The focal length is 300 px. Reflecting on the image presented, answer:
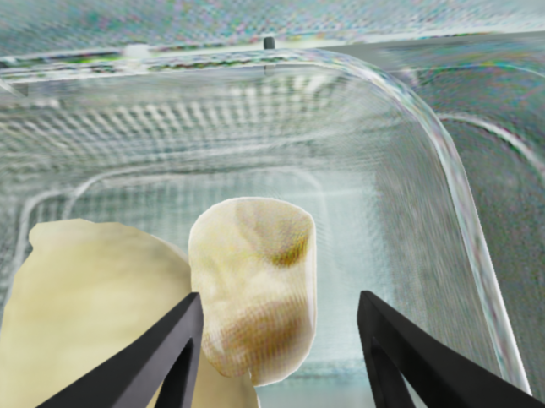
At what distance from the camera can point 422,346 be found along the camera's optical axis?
0.220 ft

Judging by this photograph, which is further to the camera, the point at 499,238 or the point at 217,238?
the point at 499,238

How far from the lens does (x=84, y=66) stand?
10.6cm

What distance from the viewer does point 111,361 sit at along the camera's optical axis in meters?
0.060

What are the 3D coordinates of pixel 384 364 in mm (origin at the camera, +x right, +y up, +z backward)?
(32, -48, -89)

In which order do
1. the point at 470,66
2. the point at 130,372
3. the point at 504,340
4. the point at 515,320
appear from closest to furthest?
the point at 130,372 < the point at 504,340 < the point at 470,66 < the point at 515,320

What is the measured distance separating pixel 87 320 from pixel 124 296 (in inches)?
0.67

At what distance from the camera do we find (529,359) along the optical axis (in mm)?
160

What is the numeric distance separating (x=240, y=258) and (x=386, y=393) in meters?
0.061

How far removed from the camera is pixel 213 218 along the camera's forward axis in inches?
4.77

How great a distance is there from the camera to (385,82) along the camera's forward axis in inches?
4.17

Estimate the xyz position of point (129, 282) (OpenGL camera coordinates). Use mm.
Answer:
(-59, -32, -117)

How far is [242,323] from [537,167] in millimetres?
156

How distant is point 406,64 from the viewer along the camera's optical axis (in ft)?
0.416

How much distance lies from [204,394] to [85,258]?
7.3cm

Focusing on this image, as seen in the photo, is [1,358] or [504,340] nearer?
[504,340]

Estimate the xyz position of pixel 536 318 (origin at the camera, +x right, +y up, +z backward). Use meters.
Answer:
(0.129, -0.058, -0.155)

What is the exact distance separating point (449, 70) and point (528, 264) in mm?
106

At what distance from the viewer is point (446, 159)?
98 millimetres

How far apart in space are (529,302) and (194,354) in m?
0.167

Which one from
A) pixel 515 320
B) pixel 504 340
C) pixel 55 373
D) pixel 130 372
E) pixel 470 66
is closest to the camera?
pixel 130 372

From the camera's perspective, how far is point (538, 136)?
14.6cm
